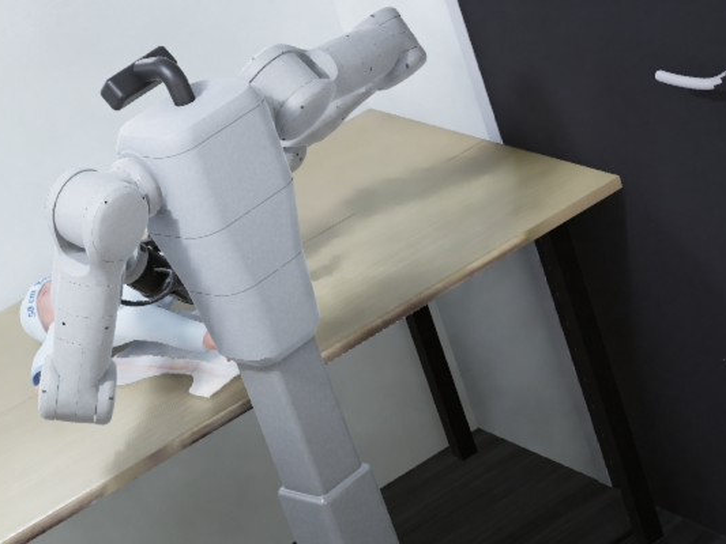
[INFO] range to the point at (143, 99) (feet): 16
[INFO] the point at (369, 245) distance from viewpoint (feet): 15
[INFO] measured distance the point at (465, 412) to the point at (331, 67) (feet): 5
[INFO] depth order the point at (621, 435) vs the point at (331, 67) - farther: point at (621, 435)
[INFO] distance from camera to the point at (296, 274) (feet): 13
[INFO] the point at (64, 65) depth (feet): 16
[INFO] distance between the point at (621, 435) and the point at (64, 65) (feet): 4
